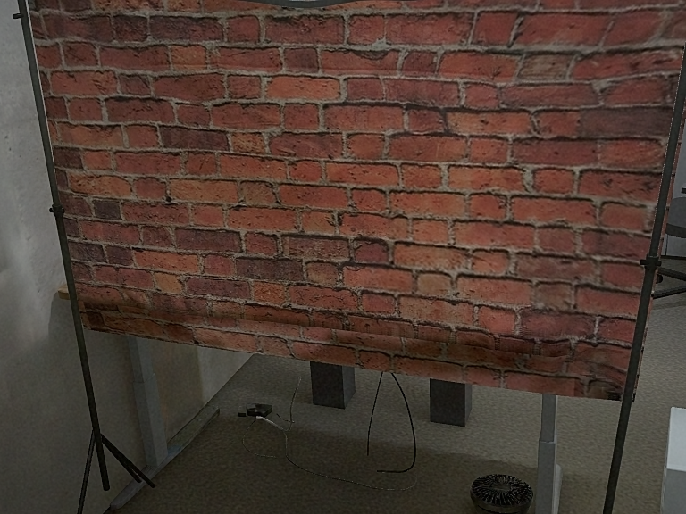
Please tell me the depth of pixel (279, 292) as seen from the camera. 7.2 ft.
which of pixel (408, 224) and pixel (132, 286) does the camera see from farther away Pixel (132, 286).
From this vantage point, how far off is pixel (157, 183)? 7.1 ft.
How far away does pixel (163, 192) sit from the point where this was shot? 7.2 ft.
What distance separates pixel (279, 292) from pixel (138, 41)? 2.4 ft.
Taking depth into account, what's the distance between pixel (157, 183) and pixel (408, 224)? 2.2 ft.
